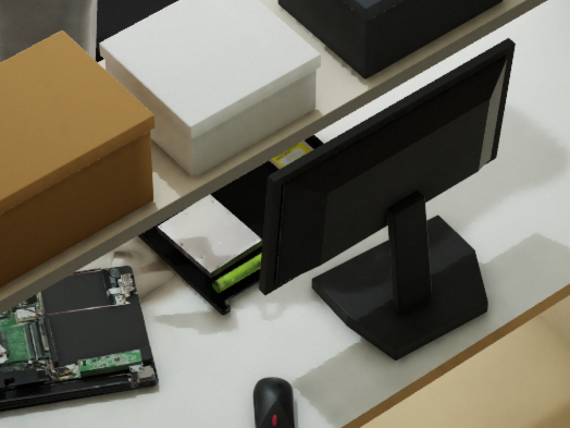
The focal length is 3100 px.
Let me know the depth of the green battery pack at [249, 268]. Give it in feet. 15.3 feet
Let me know the depth of the black computer mouse at [269, 425]. Give it in feet. 14.6 feet
Let me know the depth of the storage box at [252, 70]. Give it in feet. 12.8 feet
Let me know the depth of the point at [145, 190]. Give it in feet. 12.6 feet
Let me know the depth of the black monitor at [356, 204]. Give it in feet. 14.4 feet
Let me know the depth of the point at [219, 77]. Give it in feet. 12.7 feet
